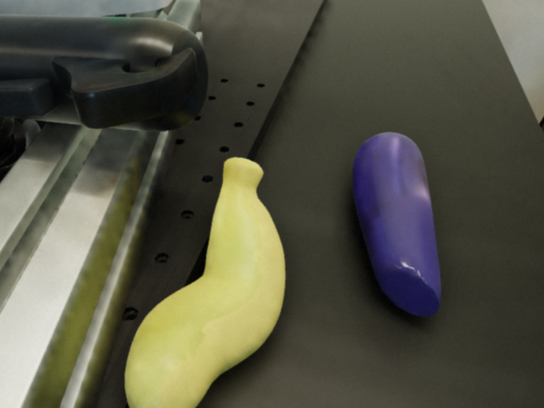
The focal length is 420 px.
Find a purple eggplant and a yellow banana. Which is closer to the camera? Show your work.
Purple eggplant: at (379, 166), depth ≈ 18.3 cm
Yellow banana: at (192, 342), depth ≈ 11.1 cm
Comparison: 11.1 < 18.3
Answer: yellow banana
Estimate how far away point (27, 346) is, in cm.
9.0
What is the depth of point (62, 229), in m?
0.118
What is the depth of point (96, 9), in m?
0.199
